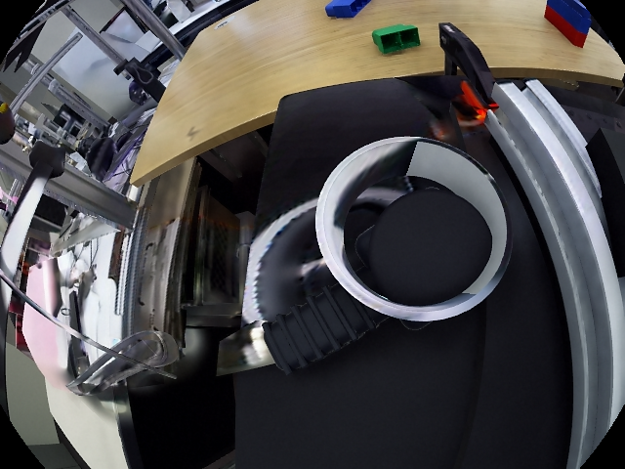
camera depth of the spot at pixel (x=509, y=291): 4.0 inches.
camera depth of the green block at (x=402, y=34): 10.9 inches.
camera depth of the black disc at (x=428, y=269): 3.9 inches.
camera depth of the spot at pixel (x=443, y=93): 6.5 inches.
